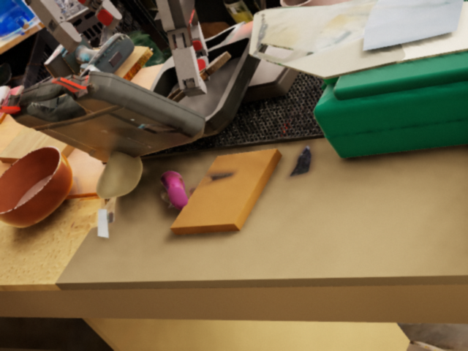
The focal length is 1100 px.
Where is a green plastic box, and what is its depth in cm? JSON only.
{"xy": [345, 112], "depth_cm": 165.5}
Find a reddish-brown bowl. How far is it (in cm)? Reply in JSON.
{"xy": [36, 187], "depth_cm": 226.9}
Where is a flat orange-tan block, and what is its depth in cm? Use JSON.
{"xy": [237, 178], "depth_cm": 184.1}
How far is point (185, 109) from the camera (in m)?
1.855
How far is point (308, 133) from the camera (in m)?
1.842
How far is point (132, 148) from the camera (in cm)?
196.4
